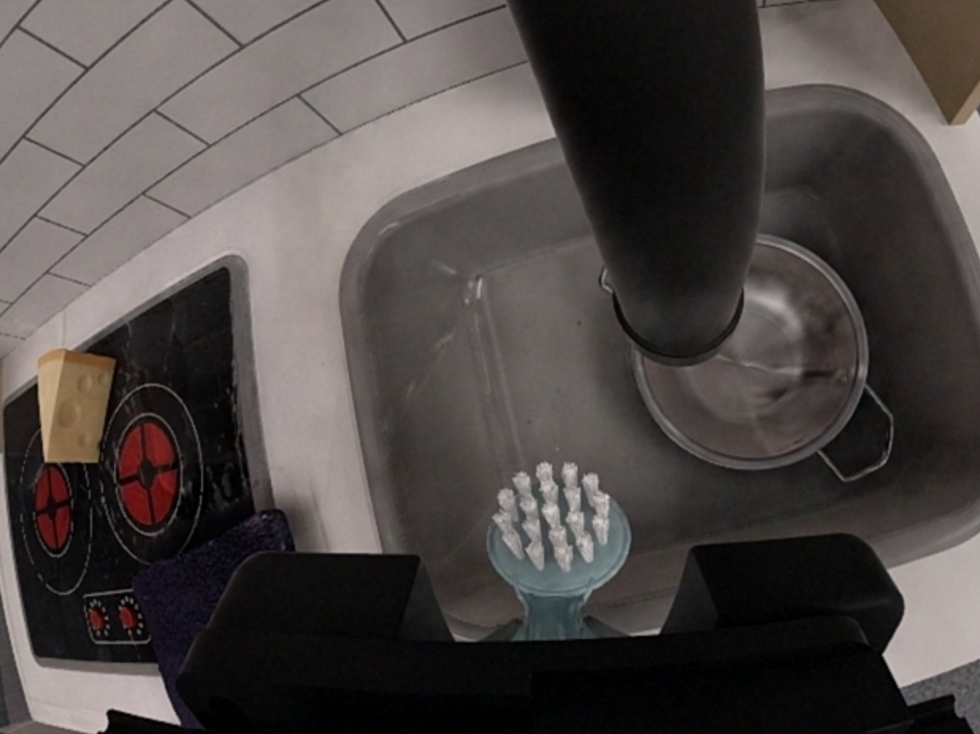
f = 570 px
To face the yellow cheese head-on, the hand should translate 243 mm left and 38 mm up.
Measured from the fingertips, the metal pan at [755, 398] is 143 mm away.
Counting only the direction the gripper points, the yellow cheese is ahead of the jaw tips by 105 mm.
